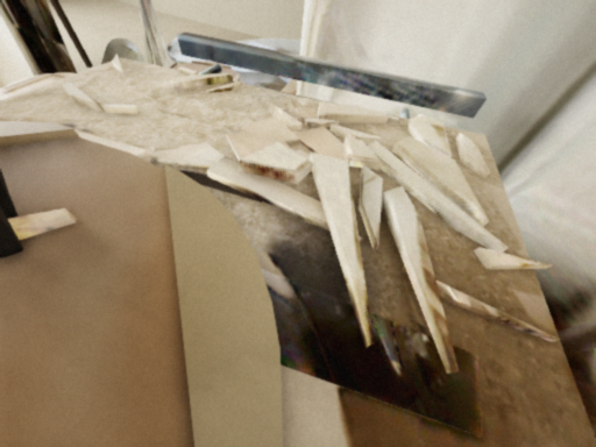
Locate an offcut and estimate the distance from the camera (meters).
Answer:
(343,214), 0.240 meters

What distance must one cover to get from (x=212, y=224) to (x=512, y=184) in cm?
88.0

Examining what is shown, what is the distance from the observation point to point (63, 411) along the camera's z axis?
143mm

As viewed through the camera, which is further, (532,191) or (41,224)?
(532,191)

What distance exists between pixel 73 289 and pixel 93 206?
95 millimetres

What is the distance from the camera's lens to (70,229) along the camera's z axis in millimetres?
221

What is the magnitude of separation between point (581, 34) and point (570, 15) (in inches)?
1.75

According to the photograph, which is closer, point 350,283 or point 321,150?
point 350,283

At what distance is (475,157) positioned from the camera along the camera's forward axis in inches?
14.13

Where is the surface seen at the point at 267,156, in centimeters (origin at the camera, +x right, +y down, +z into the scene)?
(-3.7, -8.1, 27.5)

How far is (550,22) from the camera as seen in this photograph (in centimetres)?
47.8

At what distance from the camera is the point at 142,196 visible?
0.835ft

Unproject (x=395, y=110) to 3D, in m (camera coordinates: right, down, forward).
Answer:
(0.311, -0.364, 0.726)

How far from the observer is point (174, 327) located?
0.177 meters

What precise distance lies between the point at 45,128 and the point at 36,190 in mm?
106

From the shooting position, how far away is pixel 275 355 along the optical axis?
6.30 inches

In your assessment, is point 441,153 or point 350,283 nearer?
point 350,283

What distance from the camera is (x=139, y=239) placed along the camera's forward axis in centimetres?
22.1
